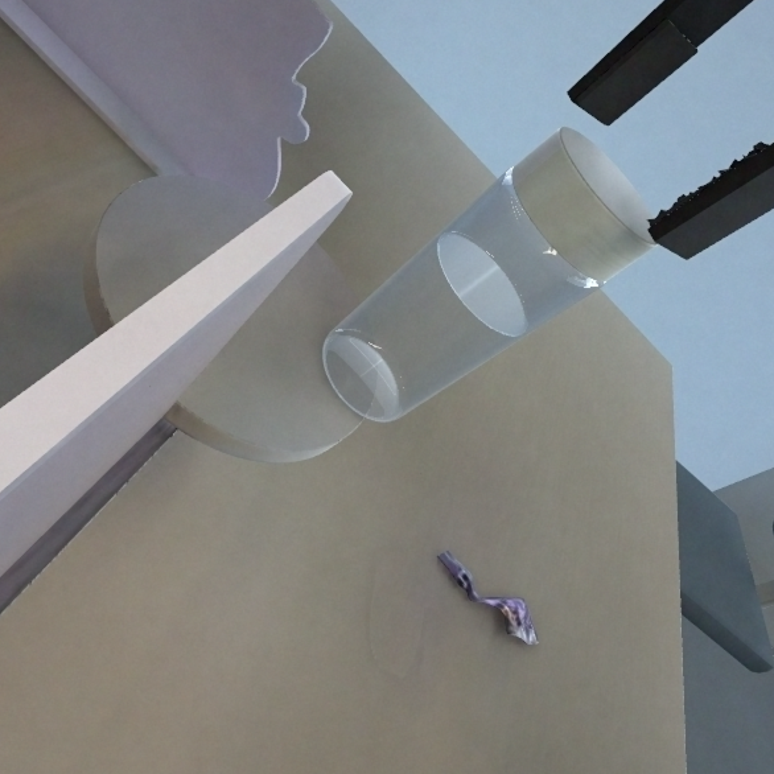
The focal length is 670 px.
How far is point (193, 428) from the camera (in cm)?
32.1
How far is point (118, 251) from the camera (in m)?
0.339
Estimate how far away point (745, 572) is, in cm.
163.6
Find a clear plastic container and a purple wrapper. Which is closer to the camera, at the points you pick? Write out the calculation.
Clear plastic container: at (448, 284), depth: about 32.0 cm
Purple wrapper: at (523, 625), depth: about 59.8 cm
Comparison: 32.0 < 59.8
Closer: clear plastic container
